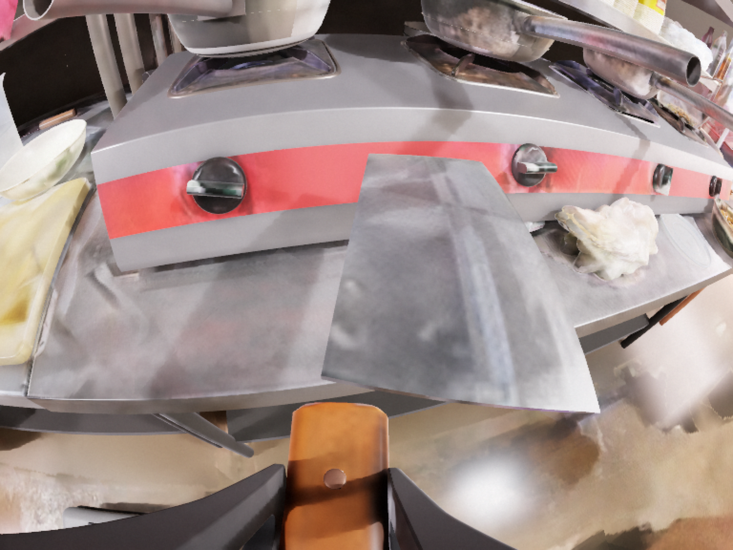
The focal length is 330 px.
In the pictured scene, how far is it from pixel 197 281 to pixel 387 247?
0.22 meters

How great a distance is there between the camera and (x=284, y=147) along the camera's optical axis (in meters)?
0.26

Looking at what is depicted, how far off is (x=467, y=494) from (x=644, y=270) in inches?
33.72

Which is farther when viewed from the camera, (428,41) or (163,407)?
(428,41)

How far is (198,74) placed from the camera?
0.922 feet

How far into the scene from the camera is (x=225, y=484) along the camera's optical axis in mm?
817

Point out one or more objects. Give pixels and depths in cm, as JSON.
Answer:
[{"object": "white bowl", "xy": [44, 172], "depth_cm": 31.2}, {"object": "stove knob", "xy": [219, 191], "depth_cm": 23.7}, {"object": "metal pan", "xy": [494, 35], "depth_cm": 29.2}, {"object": "cleaver", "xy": [423, 263], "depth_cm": 14.4}]

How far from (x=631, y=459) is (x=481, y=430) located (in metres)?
0.71

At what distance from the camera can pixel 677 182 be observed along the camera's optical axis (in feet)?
1.29

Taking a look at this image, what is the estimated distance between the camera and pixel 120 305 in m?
0.27

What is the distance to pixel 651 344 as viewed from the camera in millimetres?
1219

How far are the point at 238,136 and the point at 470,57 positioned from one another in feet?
0.99

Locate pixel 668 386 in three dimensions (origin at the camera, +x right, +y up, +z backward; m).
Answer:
(1.456, -0.536, -1.078)

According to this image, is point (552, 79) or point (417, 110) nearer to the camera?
point (417, 110)

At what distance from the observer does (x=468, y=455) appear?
36.76 inches

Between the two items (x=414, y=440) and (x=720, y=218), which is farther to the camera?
(x=414, y=440)

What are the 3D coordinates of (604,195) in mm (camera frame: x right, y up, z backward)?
(318, 107, -359)

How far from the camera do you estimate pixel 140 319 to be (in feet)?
0.85
